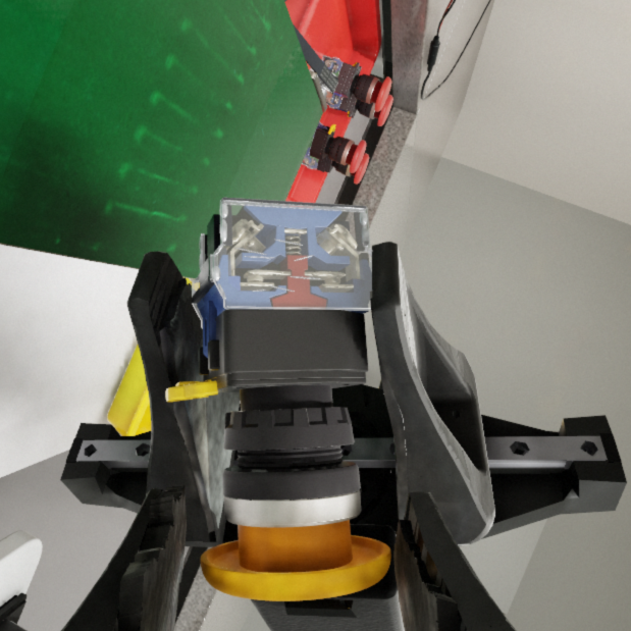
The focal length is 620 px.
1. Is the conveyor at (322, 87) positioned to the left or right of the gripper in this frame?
right
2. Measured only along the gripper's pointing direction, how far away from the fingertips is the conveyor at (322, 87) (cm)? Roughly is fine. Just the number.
37
